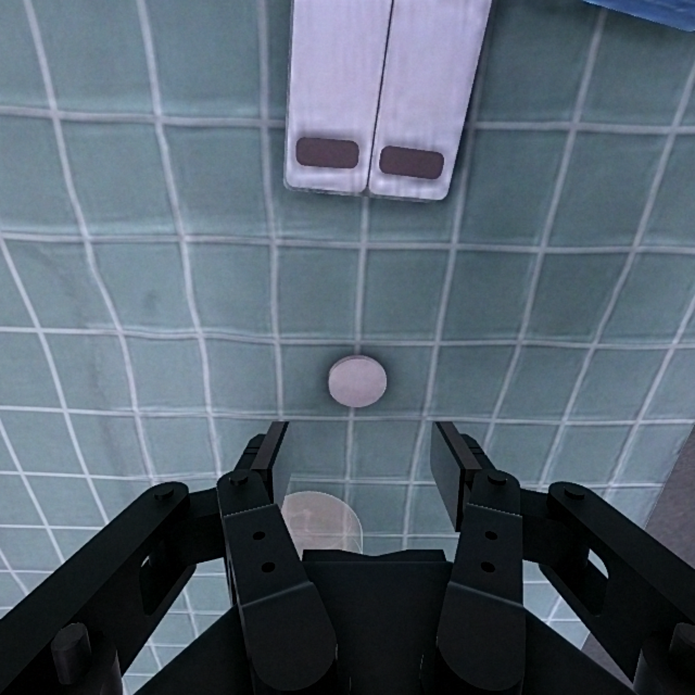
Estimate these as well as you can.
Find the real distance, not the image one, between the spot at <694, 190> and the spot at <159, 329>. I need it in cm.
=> 24.0 centimetres.
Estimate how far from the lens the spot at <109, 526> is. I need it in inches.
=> 3.6 inches.
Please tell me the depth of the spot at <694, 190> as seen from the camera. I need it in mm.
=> 158 millimetres.
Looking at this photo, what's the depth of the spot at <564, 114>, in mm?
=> 145 millimetres.
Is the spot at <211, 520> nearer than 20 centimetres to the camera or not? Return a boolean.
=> True
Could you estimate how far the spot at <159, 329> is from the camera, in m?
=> 0.186 metres.
